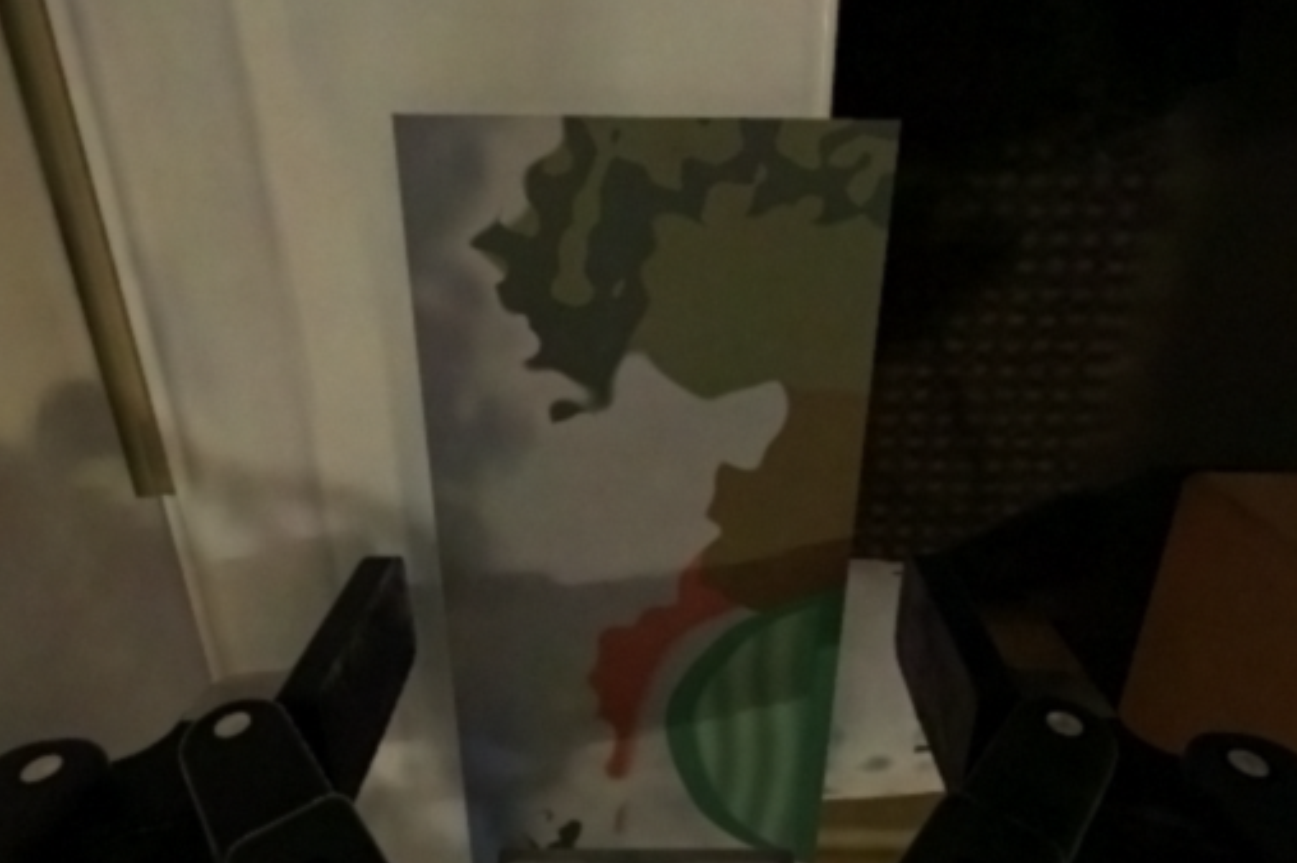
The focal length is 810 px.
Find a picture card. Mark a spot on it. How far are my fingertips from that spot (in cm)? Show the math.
Where the fingertips would meet: pixel (656, 561), depth ≈ 15.5 cm
Picture card: pixel (716, 340), depth ≈ 13.5 cm
Ahead = object depth − fingertip depth = 13.5 − 15.5 = -2.0 cm
Right of the fingertips ≈ 1.0 cm
Down from the fingertips ≈ -4.0 cm
Straight-line distance = √(ahead² + right² + down²) = √((-2.0)² + 1.0² + (-4.0)²) = 4.6 cm
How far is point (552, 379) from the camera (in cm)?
13.8
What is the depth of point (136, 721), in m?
0.153
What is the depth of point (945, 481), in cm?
83.1
